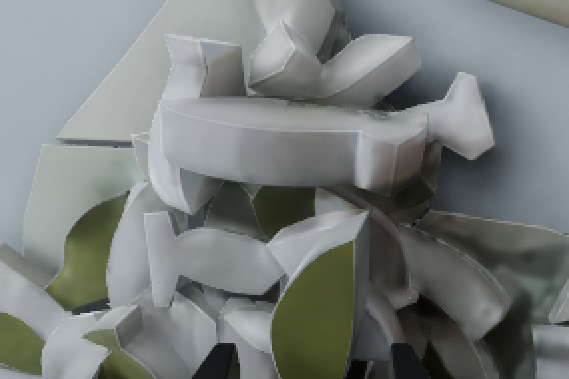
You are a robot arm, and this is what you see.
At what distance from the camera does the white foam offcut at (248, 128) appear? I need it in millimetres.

That's 127 millimetres.

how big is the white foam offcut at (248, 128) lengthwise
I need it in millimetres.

Around 59 millimetres long.

